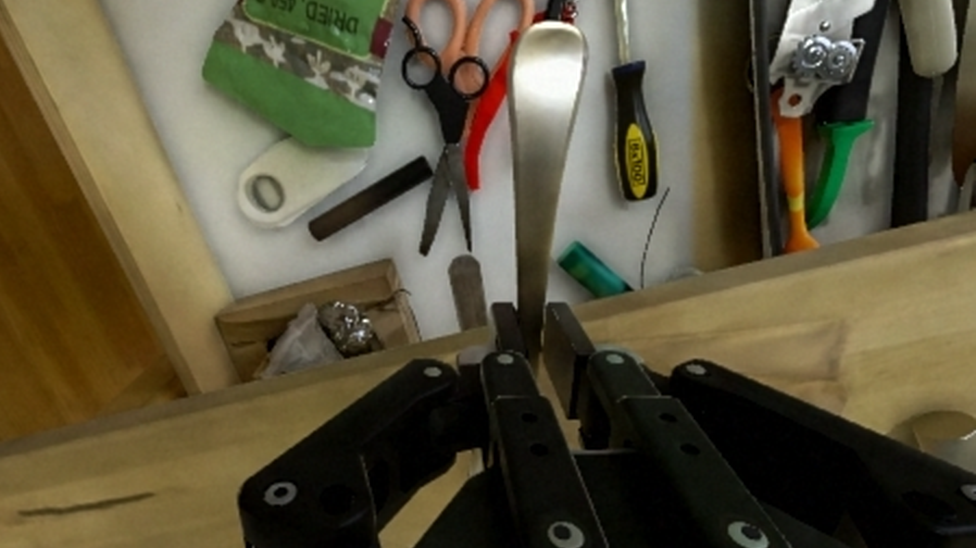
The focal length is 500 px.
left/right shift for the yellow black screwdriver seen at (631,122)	0.11 m right
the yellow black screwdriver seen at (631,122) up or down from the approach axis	up
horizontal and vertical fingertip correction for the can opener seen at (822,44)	0.22 m right / 0.10 m up
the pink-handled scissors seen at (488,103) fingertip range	0.24 m
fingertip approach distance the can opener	0.21 m
